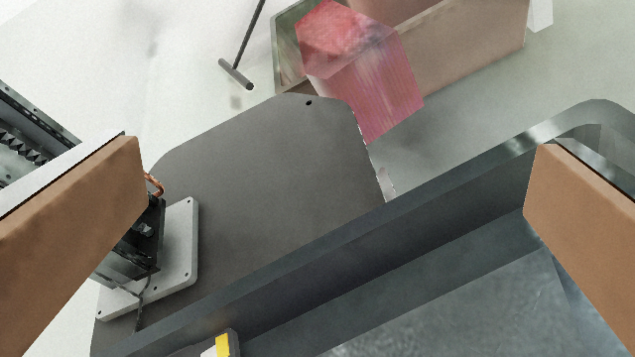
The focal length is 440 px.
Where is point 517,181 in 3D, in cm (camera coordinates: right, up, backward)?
(10.8, -0.2, -23.7)

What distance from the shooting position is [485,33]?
100.6cm

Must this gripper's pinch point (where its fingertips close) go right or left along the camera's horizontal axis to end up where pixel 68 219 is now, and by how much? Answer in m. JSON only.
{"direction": "left", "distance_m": 0.038}

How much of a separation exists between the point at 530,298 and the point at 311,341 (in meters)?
0.119

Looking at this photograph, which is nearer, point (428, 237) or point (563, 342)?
point (563, 342)

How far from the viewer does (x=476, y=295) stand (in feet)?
0.679

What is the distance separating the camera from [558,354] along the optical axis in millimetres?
179

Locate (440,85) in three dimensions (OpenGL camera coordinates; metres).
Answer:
(0.315, 0.238, -1.127)

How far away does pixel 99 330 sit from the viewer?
0.712 m

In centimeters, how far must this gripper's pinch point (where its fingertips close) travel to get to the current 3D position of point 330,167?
60.9

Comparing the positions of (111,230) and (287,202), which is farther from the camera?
(287,202)

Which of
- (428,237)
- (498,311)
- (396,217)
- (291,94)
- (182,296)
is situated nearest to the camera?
(498,311)

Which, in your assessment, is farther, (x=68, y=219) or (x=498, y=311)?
(x=498, y=311)

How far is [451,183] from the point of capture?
0.229 metres

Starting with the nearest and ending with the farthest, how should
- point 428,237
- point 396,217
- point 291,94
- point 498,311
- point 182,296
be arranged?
point 498,311 → point 396,217 → point 428,237 → point 182,296 → point 291,94

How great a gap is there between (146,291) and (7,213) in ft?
2.310

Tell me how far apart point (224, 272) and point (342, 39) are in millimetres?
540

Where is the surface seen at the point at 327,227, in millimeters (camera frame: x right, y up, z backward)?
(15, -70, -629)

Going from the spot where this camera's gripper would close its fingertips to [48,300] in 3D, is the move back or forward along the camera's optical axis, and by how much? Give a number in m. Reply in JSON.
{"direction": "back", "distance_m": 0.027}

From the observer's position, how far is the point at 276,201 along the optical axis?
2.305 ft

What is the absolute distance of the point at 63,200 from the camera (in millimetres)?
60

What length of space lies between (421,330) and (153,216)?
0.609 metres

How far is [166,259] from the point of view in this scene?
0.717 m

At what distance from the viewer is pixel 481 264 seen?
231 millimetres

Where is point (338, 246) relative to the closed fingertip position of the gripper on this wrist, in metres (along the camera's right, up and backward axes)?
(0.008, -0.037, -0.153)

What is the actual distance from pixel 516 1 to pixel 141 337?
0.992 meters

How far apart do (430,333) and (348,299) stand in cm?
5.5
